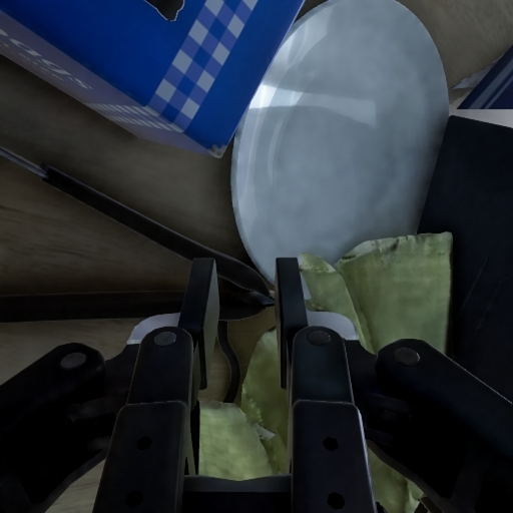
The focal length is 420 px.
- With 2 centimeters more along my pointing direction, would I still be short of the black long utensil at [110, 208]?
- yes
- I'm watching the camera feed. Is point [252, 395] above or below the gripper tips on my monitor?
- below
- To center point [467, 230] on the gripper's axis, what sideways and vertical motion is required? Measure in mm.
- 135 millimeters right / 35 millimeters down
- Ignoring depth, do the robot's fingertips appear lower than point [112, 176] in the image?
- yes
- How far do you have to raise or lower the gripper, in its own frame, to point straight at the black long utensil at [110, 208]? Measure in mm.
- 12 millimeters up
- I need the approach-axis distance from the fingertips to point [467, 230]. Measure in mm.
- about 121 millimeters
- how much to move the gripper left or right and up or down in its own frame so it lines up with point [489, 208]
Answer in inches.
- 5.6 inches right / 0.7 inches down
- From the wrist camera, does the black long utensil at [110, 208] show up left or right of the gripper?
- left
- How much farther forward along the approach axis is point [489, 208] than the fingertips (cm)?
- about 11.6 centimeters
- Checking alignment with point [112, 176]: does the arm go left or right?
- left
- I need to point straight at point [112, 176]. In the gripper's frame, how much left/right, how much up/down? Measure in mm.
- 60 millimeters left / 18 millimeters up
